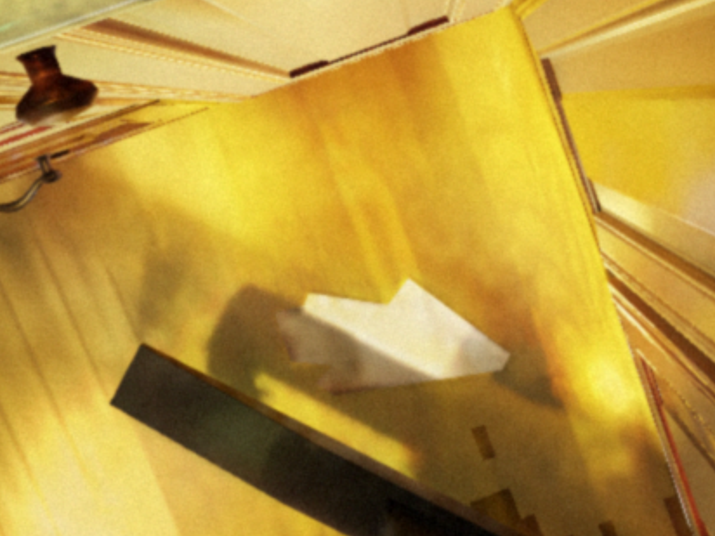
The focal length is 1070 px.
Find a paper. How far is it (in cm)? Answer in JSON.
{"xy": [325, 328], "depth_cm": 118.3}
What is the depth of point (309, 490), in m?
1.066
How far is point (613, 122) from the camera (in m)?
0.717
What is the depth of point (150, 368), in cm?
107.6
